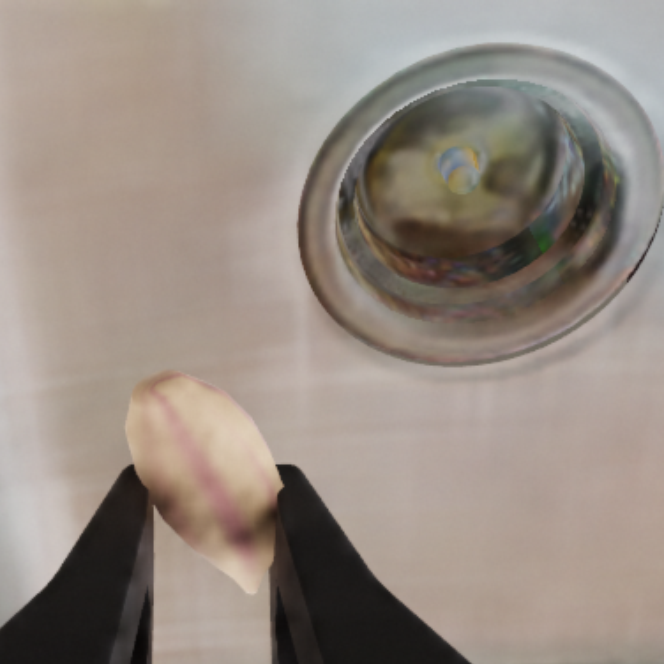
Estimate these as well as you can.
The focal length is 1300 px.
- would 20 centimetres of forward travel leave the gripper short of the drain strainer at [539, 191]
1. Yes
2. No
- 1
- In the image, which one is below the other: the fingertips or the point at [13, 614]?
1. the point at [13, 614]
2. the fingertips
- 1
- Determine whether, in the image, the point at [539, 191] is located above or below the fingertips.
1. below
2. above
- 2
